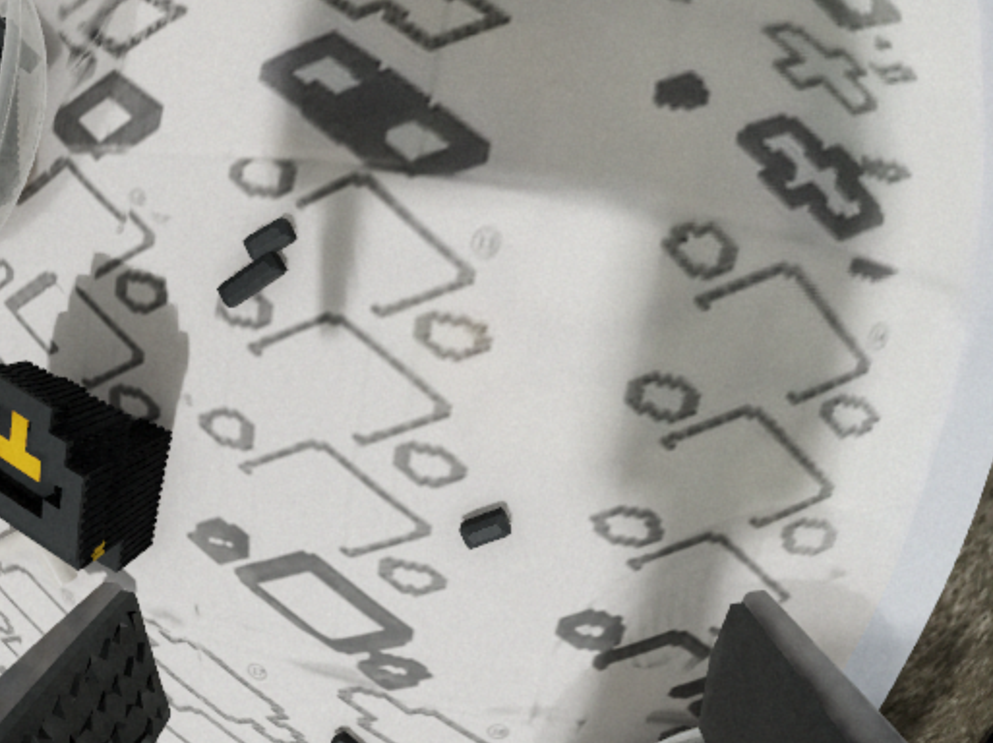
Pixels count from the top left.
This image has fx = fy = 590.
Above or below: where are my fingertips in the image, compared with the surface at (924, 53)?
below
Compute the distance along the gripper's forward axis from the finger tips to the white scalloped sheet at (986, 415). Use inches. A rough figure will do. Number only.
3
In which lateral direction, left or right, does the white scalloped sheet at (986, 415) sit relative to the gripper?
right
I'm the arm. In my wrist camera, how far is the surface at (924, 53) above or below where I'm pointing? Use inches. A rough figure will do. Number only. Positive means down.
-5
